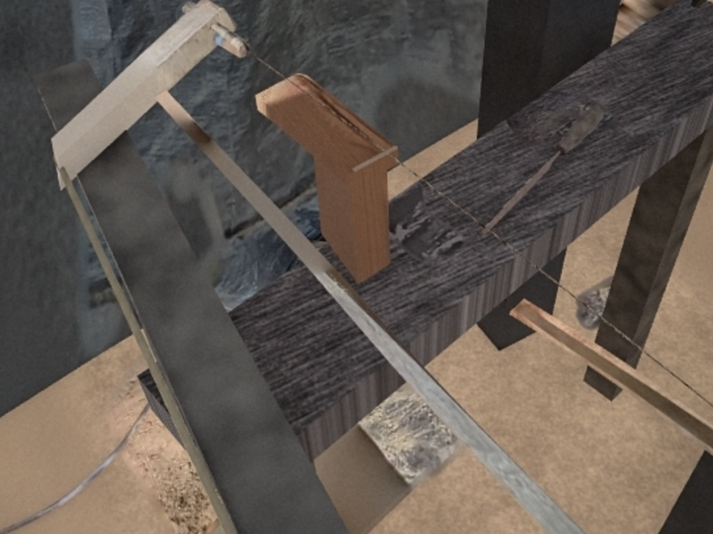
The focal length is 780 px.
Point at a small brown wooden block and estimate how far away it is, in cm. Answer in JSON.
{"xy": [356, 185], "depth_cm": 69.0}
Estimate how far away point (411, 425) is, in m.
1.58
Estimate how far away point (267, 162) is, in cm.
162.1
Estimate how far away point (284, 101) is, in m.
0.76
